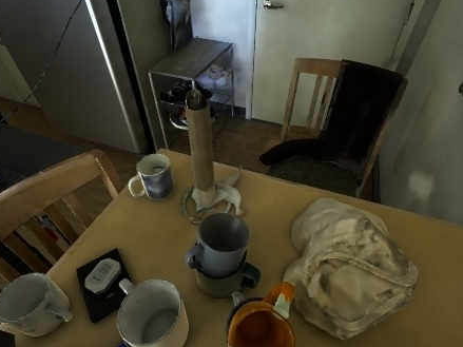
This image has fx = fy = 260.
In the real world, the longest dimension of the white mug @ (x=40, y=296) is about 106mm.
The estimated width of the cream cloth bag is 217mm.
